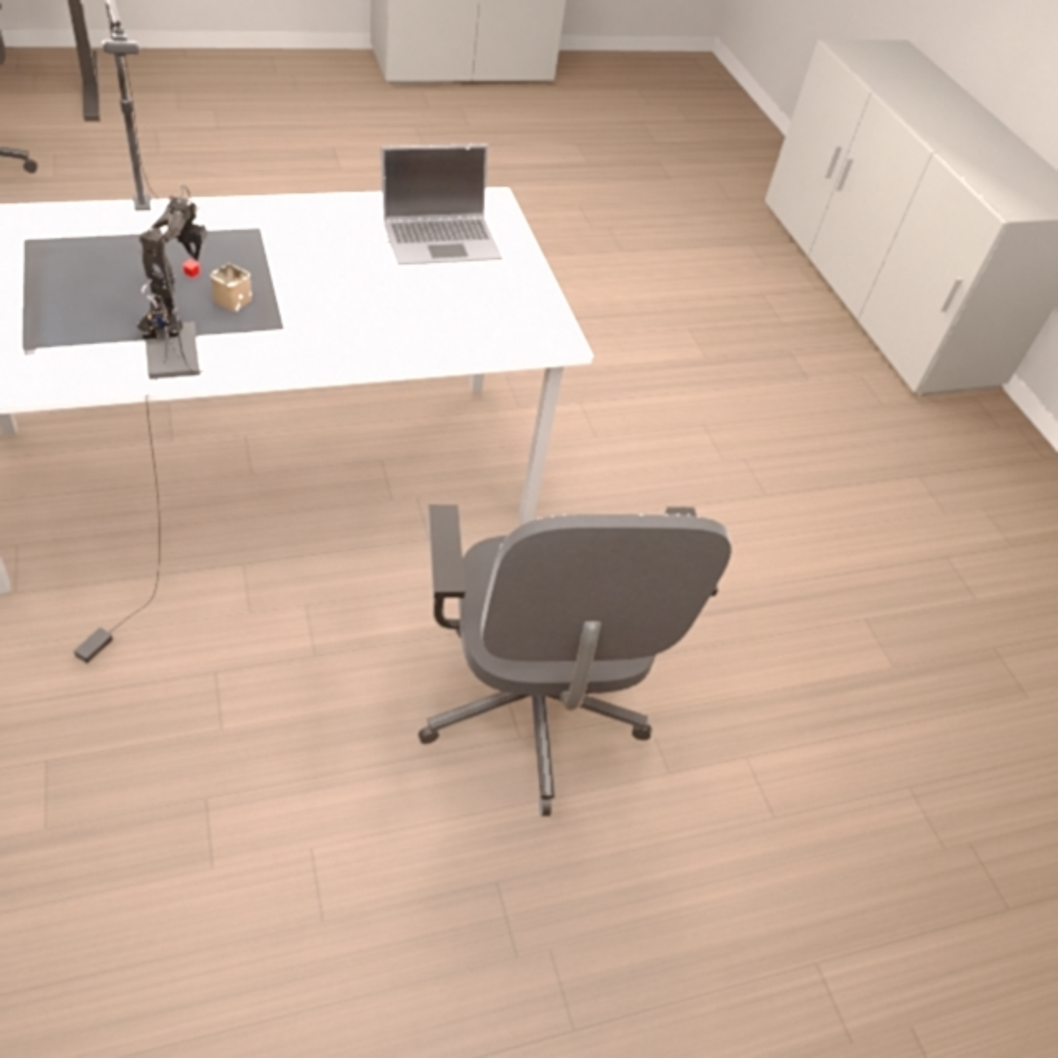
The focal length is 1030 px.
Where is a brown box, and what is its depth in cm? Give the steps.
Location: (228, 295)
Edges: (231, 264), (231, 310)
Apparent size = 310 − 264 = 46 px
Real size ≈ 12.7 cm
Depth = focal length × real size ÷ apparent size = 1030 × 12.7 ÷ 46 = 284.4 cm
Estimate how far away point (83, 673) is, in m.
2.78
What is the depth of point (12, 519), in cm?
310.0
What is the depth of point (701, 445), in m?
3.73
